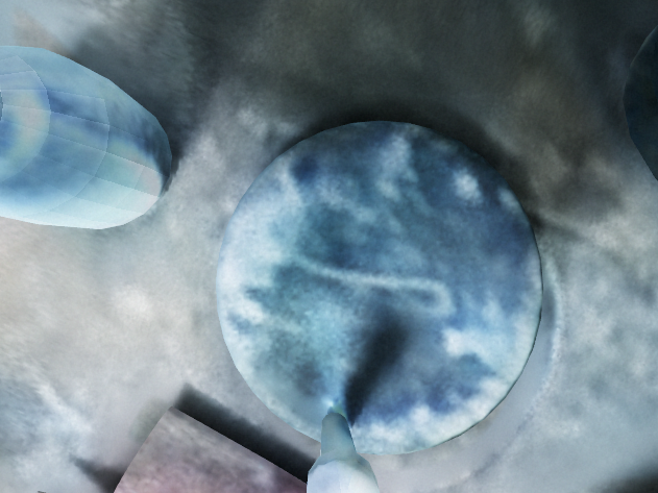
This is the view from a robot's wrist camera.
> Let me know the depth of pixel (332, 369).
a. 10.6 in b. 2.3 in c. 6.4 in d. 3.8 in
c
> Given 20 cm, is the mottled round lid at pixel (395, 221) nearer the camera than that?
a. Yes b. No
a
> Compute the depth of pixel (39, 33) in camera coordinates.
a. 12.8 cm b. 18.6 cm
b
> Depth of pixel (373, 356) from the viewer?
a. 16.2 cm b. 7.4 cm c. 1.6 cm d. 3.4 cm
a
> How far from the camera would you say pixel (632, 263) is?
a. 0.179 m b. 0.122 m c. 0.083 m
a
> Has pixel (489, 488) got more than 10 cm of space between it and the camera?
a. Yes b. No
a
